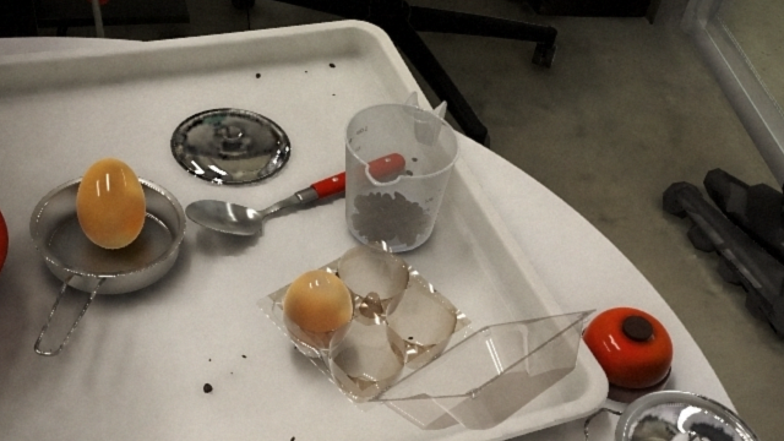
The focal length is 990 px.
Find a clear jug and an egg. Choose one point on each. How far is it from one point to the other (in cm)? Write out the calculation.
Clear jug: at (419, 145), depth ≈ 75.1 cm
Egg: at (102, 190), depth ≈ 67.1 cm
Offset across the image ≈ 21.5 cm
Depth offset = 75.1 − 67.1 = 8.0 cm
Straight-line distance = √(offset across the image² + depth offset²) = √(21.5² + 8.0²) = 22.9 cm
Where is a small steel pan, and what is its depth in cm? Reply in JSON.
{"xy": [86, 260], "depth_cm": 68.8}
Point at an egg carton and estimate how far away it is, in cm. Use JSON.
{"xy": [410, 374], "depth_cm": 62.2}
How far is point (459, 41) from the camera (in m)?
2.21
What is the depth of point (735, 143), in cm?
215.8
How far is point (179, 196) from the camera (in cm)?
74.7
